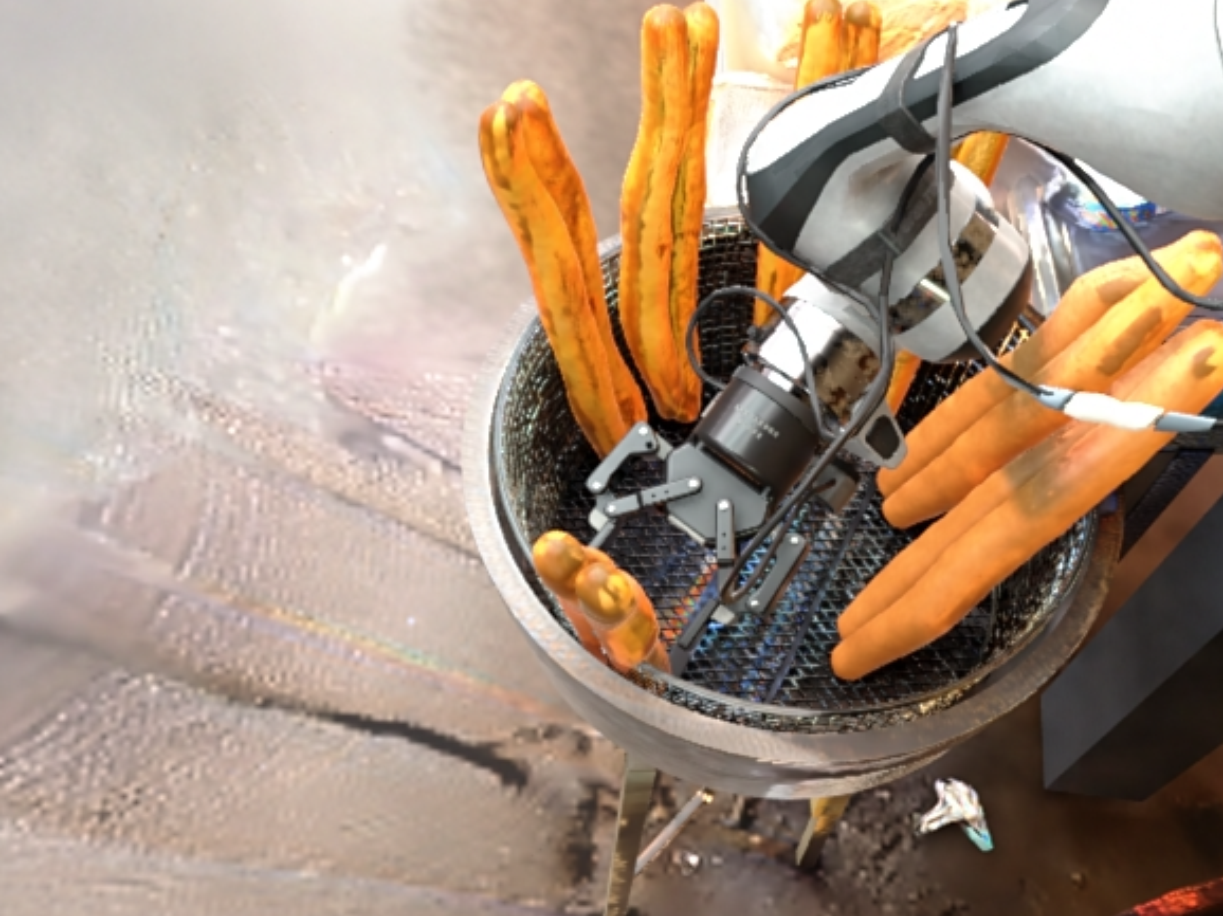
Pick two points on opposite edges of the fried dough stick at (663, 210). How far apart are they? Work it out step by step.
Physical size ~ 6.7 cm
Opposite edges: (620, 208), (704, 213)
Size in the image = sqrt((704 - 620)**2 + (213 - 208)**2) = 84 px
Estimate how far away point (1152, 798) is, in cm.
166.9
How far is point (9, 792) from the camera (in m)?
1.571
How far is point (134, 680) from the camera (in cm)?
165.6
